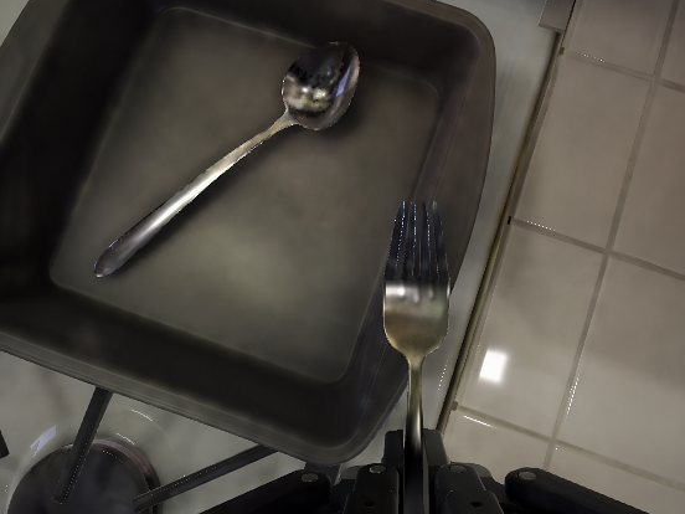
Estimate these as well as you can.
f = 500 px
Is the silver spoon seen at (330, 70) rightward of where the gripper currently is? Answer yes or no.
No
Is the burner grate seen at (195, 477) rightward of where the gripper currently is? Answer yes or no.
No
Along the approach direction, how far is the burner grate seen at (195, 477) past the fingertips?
The burner grate seen at (195, 477) is 78 millimeters ahead.
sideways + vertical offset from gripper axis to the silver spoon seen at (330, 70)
The in-plane displacement from the gripper axis to the silver spoon seen at (330, 70) amounts to 43 millimeters to the left and 180 millimeters up.
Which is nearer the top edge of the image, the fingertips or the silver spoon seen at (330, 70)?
The silver spoon seen at (330, 70) is nearer the top of the image than the fingertips.
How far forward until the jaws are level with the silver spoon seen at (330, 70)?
76 millimeters.
